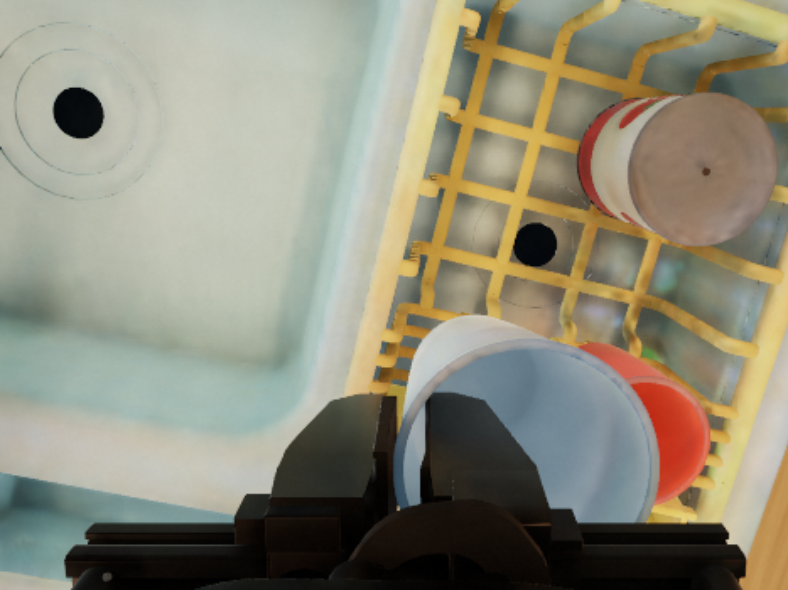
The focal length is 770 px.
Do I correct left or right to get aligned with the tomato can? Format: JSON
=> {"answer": "right"}
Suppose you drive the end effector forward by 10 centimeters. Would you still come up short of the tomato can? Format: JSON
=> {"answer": false}
